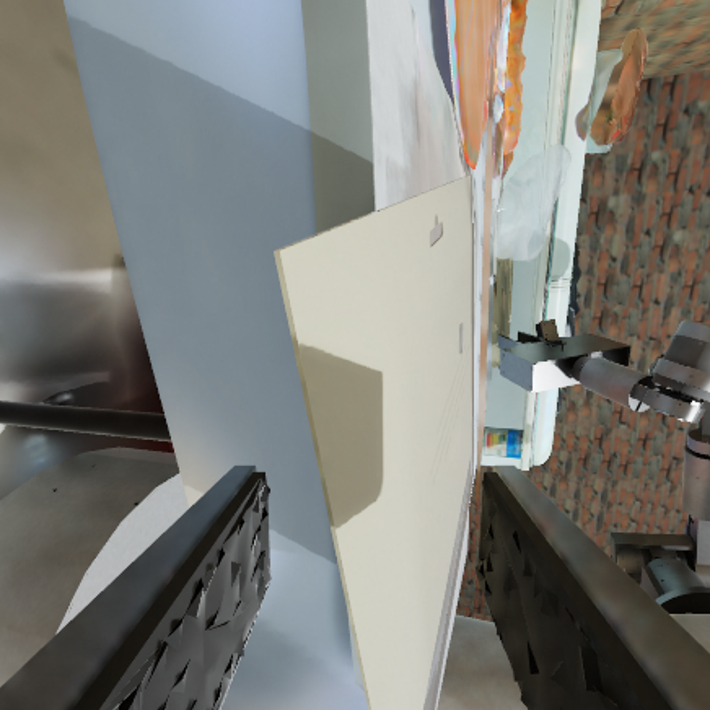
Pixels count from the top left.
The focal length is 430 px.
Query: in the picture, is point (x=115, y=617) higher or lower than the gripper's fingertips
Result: lower
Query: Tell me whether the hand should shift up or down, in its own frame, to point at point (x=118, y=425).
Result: down
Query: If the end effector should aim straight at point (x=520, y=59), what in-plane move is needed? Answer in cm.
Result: right: 11.8 and up: 24.1
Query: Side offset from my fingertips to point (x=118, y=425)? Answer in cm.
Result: left: 22.4
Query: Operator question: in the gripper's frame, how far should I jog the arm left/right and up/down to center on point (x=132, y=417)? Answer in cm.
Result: left: 21.1 and down: 5.2
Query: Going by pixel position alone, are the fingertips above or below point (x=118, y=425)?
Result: below
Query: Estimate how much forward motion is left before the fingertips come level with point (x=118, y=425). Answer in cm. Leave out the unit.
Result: 28.6
